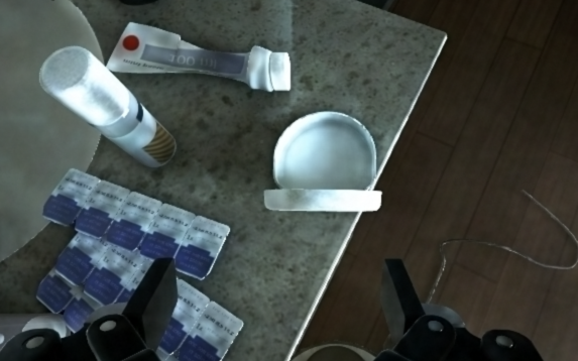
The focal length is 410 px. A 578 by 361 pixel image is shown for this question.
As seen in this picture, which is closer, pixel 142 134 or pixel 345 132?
pixel 142 134

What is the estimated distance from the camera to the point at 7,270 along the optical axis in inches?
13.15

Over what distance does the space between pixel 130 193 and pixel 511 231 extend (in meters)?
1.125

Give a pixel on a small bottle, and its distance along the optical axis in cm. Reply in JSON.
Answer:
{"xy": [135, 125], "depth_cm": 28.5}

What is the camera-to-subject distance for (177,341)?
28.5 cm

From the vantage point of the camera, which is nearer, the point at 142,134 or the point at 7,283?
the point at 142,134

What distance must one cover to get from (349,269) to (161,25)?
3.034 ft

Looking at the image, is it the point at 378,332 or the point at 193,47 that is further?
the point at 378,332

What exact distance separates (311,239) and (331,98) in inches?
4.81

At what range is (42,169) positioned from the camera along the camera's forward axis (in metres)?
0.519

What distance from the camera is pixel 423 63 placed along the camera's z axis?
34.6cm

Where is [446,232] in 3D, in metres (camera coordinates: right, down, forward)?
(0.456, 0.150, 1.165)

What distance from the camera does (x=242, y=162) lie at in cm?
33.8

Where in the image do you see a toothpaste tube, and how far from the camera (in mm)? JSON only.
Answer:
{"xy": [147, 48], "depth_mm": 371}

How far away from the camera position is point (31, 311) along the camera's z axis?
0.322 meters

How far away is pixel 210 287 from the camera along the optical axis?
1.020 feet

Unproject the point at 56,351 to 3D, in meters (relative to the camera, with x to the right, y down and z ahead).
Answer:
(-0.067, 0.049, 0.119)

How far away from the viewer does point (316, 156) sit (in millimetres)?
330

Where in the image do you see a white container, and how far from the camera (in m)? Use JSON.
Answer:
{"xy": [315, 142], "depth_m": 0.333}

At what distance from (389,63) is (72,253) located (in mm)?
299
